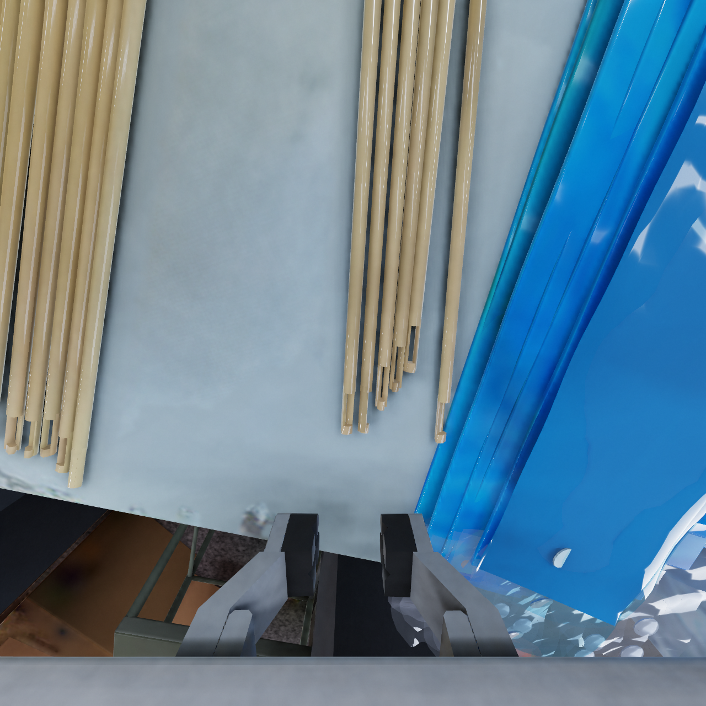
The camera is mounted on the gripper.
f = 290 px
- measured distance the cleaning rod located at [67, 304] to the spot at pixel [488, 42] (centimetres): 19.8
- measured distance the spot at pixel [294, 618] to the stool located at [134, 635] (centimetres): 87.0
- measured distance the spot at pixel [294, 343] to the spot at pixel [487, 207] (centimetres): 10.2
